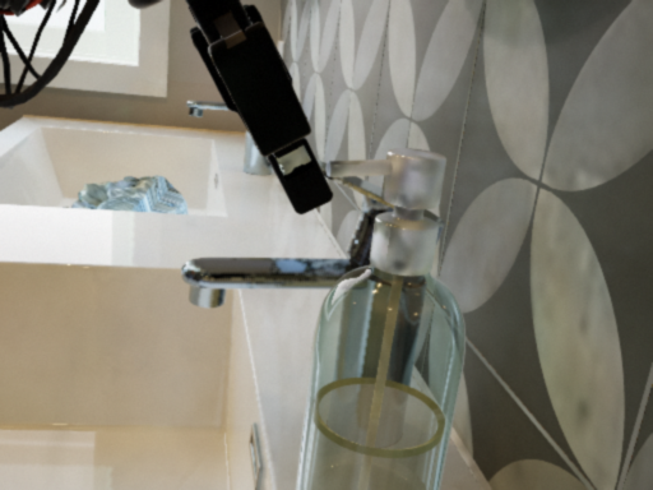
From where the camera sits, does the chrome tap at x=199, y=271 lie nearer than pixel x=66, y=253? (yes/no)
yes
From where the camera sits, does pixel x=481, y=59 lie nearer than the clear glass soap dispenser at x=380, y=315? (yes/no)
no
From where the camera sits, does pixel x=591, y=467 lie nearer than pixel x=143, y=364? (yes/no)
yes
